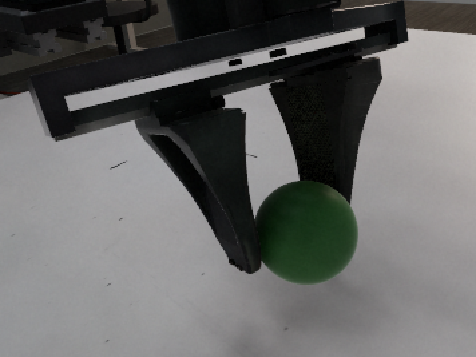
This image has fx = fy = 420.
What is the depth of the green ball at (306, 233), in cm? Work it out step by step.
True size ~ 4.2 cm
Edge pixels: (306, 180), (306, 284)
Size in pixels = 284 - 180 = 104 px
Distance from the camera = focal length * true size / size in pixels = 420 * 4.2 / 104 = 17.0 cm
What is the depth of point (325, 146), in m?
0.18
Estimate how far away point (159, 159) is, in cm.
32.3
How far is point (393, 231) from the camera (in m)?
0.23
